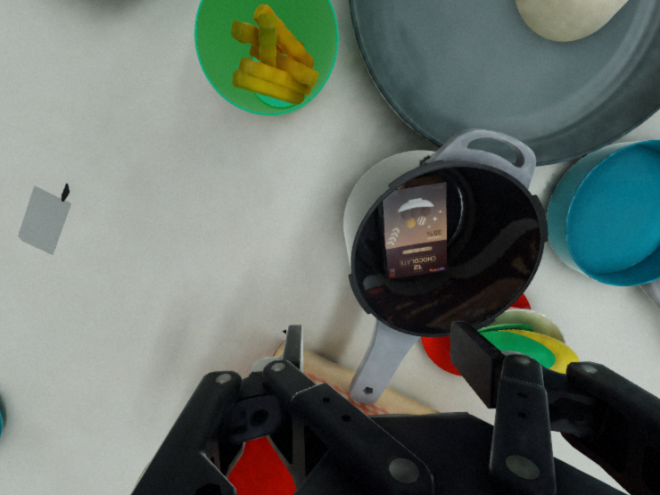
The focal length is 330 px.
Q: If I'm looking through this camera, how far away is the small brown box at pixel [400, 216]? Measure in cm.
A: 25.0 cm.
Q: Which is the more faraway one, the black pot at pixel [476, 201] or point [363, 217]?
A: The black pot at pixel [476, 201].
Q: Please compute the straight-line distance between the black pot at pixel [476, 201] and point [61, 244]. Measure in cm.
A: 34.7 cm.
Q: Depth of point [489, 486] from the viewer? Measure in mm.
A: 76 mm.
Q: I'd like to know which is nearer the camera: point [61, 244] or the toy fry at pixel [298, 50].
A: The toy fry at pixel [298, 50].
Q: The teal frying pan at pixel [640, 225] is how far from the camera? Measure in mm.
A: 293 mm.
